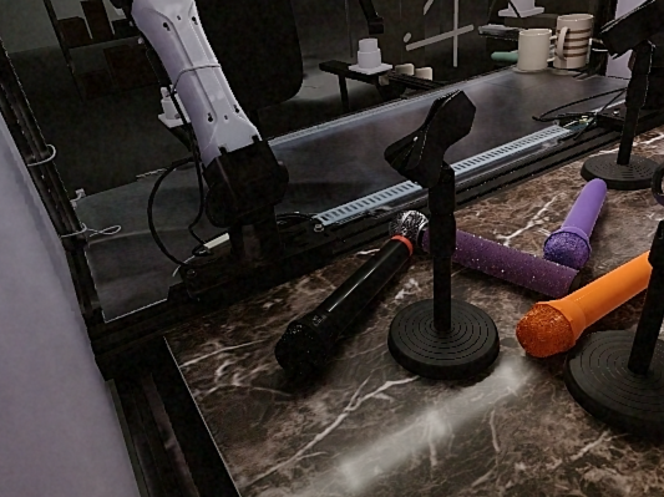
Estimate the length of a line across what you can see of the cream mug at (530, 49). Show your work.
True size ≈ 7.5 cm
Endpoints: (518, 49), (549, 50)
Size in pixels = √((549 - 518)² + (50 - 49)²) = 31 px
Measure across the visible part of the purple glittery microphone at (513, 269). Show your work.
True size ≈ 3.6 cm
Endpoints: (509, 281), (520, 250)
Size in pixels = √((520 - 509)² + (281 - 250)²) = 33 px
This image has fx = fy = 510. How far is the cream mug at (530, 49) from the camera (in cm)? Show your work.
Depth = focal length · true size / size in pixels = 510 · 7.5 / 31 = 123.4 cm
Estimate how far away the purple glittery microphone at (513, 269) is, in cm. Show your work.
Depth = focal length · true size / size in pixels = 510 · 3.6 / 33 = 55.6 cm
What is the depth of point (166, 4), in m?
0.551
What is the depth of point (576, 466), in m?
0.393
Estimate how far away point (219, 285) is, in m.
0.615
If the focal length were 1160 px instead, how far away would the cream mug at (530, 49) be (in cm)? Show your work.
Depth = focal length · true size / size in pixels = 1160 · 7.5 / 31 = 280.6 cm
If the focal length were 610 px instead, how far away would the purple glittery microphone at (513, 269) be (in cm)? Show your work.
Depth = focal length · true size / size in pixels = 610 · 3.6 / 33 = 66.5 cm
